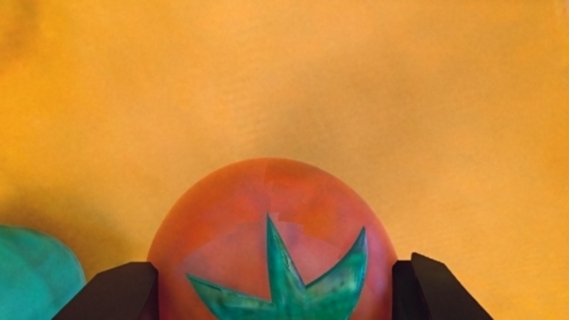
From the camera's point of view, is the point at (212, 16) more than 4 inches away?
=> yep
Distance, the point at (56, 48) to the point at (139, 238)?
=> about 2.7 inches
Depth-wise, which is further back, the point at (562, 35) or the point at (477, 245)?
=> the point at (477, 245)
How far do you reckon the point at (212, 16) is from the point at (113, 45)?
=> about 1.3 inches
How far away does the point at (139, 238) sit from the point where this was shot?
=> about 8.2 inches
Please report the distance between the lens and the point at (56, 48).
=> about 7.2 inches
